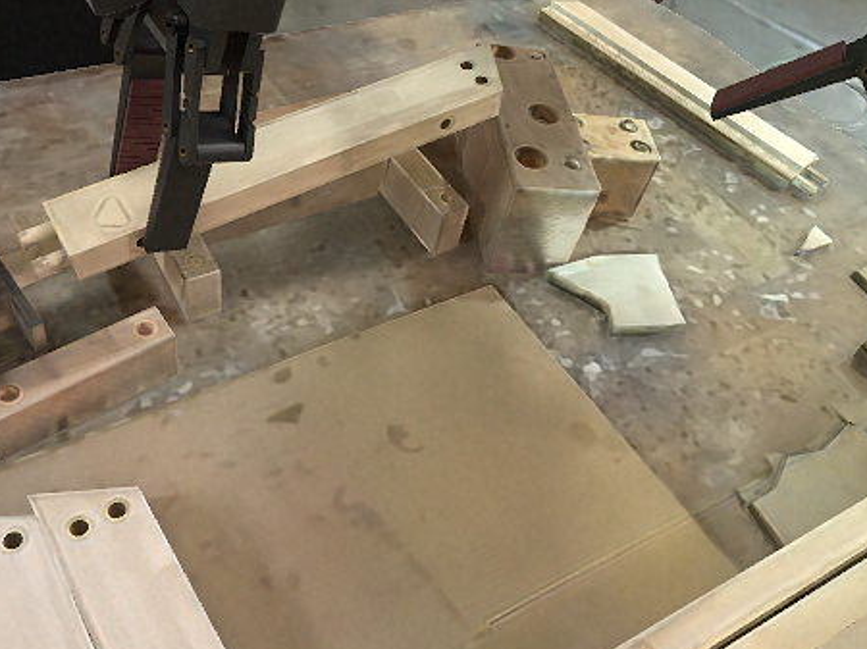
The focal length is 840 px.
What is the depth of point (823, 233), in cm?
65.4
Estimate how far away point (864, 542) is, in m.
0.428
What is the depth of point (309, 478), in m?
0.451
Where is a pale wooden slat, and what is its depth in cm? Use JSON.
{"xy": [365, 124], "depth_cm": 48.7}
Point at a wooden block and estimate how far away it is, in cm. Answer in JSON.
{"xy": [0, 409], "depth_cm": 41.8}
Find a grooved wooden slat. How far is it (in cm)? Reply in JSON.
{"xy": [792, 162], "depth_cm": 69.0}
